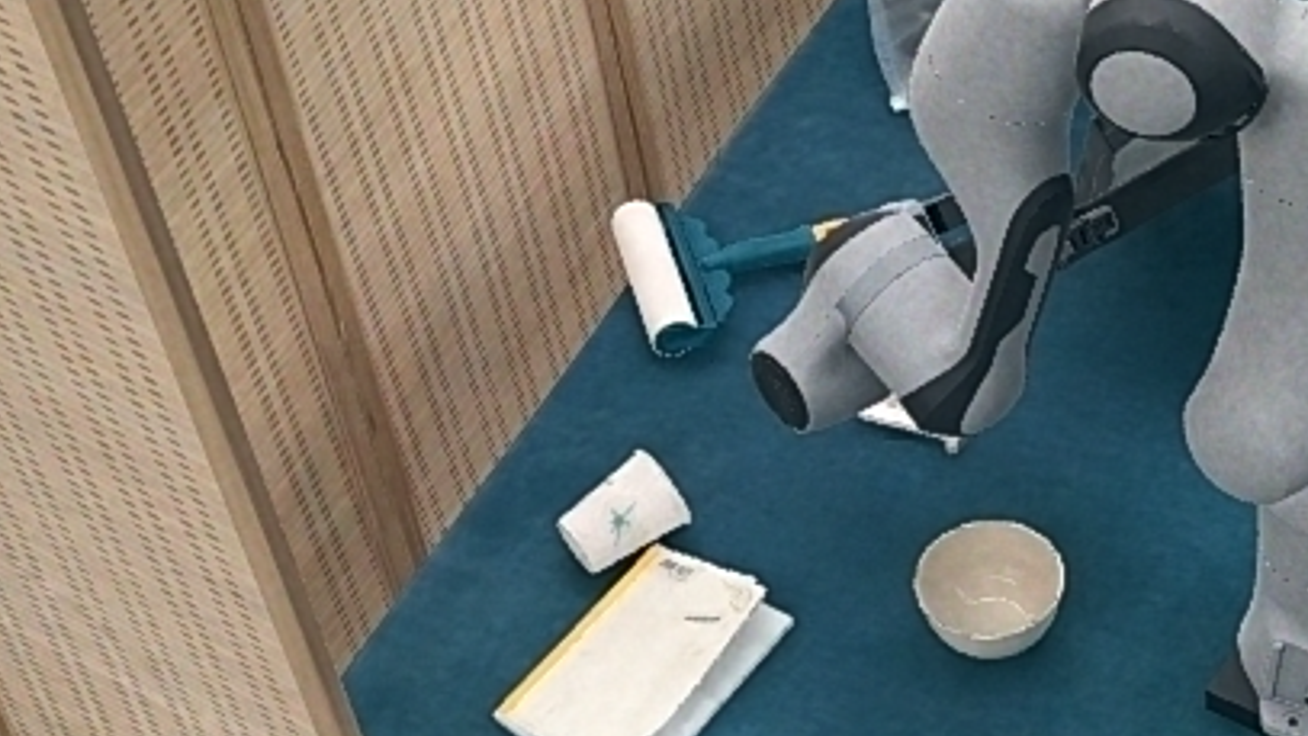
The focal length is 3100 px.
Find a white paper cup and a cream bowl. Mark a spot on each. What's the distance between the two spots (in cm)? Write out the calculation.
White paper cup: pixel (631, 509), depth ~ 255.2 cm
Cream bowl: pixel (994, 576), depth ~ 250.5 cm
Gap in the image plane ~ 29.9 cm
Depth gap = 255.2 - 250.5 = 4.7 cm
Distance = sqrt(gap in the image plane**2 + depth gap**2) = sqrt(29.9**2 + 4.7**2) = 30.3 cm
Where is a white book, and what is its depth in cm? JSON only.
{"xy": [625, 660], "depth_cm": 250.5}
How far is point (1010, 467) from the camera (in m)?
2.60
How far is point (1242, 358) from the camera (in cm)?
208.8
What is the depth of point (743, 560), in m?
2.57
